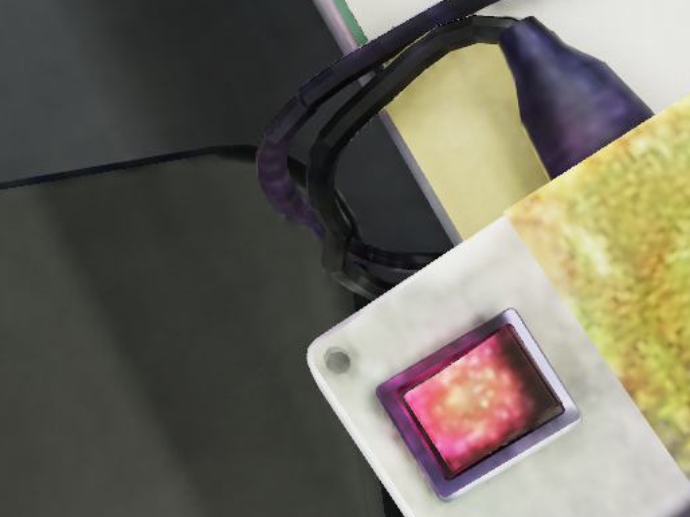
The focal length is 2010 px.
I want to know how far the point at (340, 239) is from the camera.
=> The camera is 537mm from the point at (340, 239).
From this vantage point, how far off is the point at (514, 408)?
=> It's roughly 385mm from the lens.
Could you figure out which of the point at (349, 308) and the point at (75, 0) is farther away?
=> The more distant is the point at (75, 0).
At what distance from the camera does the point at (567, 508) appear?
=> That's 384mm.
